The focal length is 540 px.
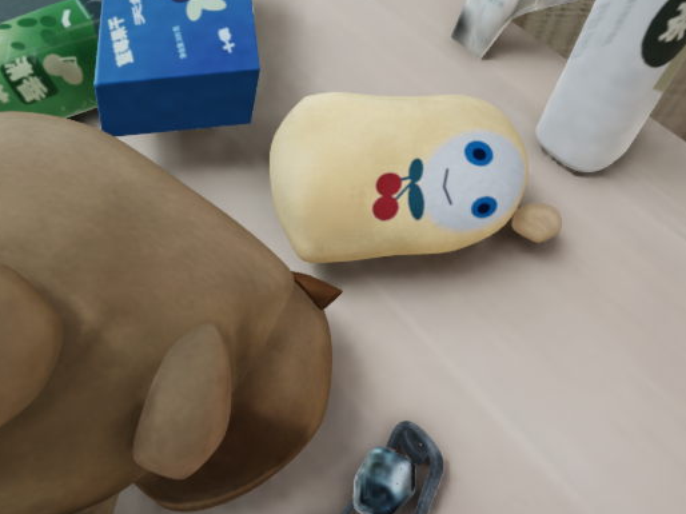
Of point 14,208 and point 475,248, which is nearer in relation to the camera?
point 14,208

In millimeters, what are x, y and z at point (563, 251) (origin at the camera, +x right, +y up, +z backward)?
(147, 0, -365)

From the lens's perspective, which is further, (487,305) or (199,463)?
(487,305)

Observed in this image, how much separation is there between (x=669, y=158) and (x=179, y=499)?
1.337 ft

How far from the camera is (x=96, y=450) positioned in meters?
0.16

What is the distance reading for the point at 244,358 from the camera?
210 millimetres

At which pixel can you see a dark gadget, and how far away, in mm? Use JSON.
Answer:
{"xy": [381, 490], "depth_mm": 255}

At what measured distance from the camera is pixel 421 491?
0.28 m

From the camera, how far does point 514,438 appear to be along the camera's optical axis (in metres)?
0.29

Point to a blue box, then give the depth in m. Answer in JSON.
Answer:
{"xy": [174, 75], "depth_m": 0.318}

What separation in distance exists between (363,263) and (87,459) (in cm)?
22.6

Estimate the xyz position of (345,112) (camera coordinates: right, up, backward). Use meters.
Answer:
(0.001, 0.083, -0.337)

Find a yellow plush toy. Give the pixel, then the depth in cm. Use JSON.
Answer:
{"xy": [407, 164], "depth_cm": 31.2}

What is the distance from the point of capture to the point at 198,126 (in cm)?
35.2

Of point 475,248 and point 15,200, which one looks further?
point 475,248

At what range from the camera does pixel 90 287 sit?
16.8 centimetres

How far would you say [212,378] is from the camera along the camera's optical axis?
17.0cm

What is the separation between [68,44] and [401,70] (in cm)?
24.7

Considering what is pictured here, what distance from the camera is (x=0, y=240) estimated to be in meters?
0.16

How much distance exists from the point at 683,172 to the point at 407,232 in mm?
241
